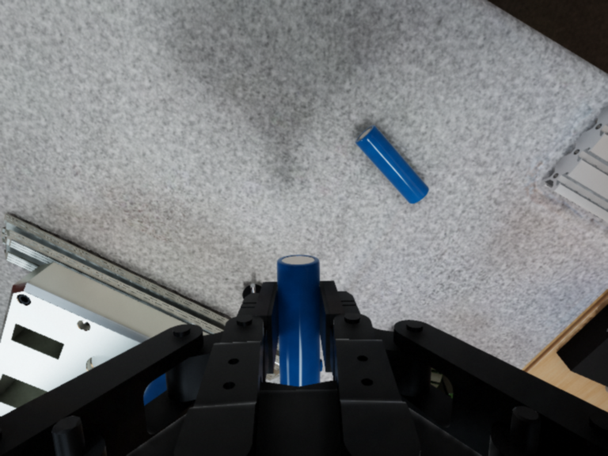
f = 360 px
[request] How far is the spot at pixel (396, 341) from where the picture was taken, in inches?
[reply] 4.2 in or so.
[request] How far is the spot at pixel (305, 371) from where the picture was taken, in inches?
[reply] 5.9 in or so.
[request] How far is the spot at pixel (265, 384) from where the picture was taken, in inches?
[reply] 3.4 in or so.
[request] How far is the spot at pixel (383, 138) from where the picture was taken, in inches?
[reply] 9.8 in or so.
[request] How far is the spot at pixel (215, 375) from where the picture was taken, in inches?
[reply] 3.1 in or so.
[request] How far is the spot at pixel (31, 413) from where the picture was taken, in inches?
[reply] 2.9 in or so.
